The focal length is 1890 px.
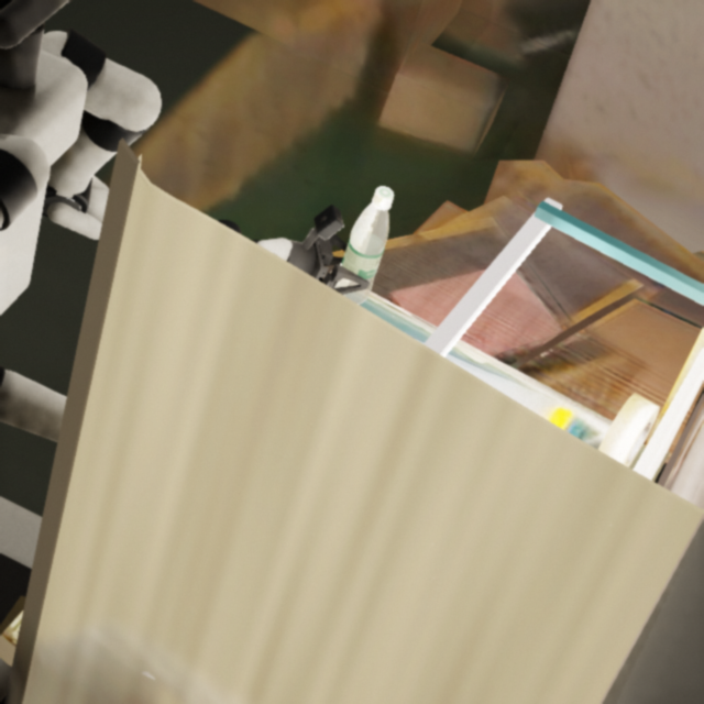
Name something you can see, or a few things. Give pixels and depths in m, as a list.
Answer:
- bottle (365, 239): 3.051 m
- large white tape roll (642, 415): 2.957 m
- flat panel (573, 283): 3.737 m

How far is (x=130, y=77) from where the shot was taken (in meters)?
2.67

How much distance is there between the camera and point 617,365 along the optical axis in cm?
363.0

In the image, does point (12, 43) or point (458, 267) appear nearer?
point (12, 43)

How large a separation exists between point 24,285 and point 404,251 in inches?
41.63

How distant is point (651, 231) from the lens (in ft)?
13.13

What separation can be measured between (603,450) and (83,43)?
102.2 centimetres

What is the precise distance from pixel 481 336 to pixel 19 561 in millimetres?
947

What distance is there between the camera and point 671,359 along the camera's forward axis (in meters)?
3.69

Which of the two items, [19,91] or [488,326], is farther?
[488,326]

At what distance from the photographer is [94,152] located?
2748 mm

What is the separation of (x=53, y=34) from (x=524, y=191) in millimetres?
1569

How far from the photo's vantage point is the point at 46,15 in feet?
7.96

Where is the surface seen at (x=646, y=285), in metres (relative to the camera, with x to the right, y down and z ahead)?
(0.602, -0.136, 3.859)

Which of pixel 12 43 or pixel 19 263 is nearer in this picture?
pixel 12 43

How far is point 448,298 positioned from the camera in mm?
3591

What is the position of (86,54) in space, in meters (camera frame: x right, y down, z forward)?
(-0.371, -0.415, 2.635)

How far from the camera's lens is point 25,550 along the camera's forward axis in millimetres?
3273
